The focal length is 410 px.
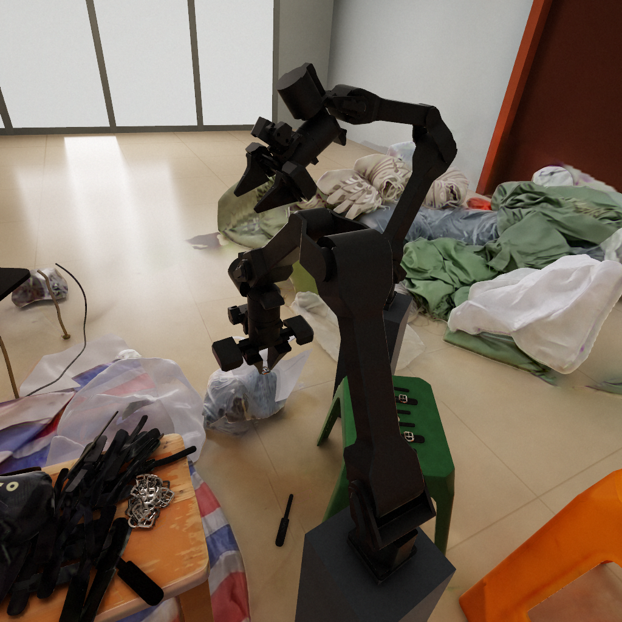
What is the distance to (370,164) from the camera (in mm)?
2282

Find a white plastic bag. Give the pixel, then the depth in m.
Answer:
(563, 337), 1.308 m

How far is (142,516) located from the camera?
529 mm

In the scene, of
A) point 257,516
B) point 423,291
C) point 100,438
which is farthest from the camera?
point 423,291

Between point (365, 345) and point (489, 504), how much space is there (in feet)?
2.76

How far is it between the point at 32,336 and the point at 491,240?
1.97m

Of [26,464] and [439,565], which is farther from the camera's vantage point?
[26,464]

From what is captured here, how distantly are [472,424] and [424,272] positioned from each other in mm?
754

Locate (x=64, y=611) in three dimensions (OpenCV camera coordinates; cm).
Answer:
(-26.4, 32.2, 43.5)

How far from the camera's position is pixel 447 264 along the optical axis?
1.84 m

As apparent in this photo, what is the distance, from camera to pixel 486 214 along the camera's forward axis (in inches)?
87.82

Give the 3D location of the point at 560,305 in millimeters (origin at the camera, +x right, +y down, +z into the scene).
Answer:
(799, -17, 1300)

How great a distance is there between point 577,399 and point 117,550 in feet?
4.64

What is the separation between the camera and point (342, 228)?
1.568 ft

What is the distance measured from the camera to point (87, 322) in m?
1.52

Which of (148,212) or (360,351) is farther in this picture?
(148,212)

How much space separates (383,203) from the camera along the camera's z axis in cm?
225.5

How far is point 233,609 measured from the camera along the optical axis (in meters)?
0.77
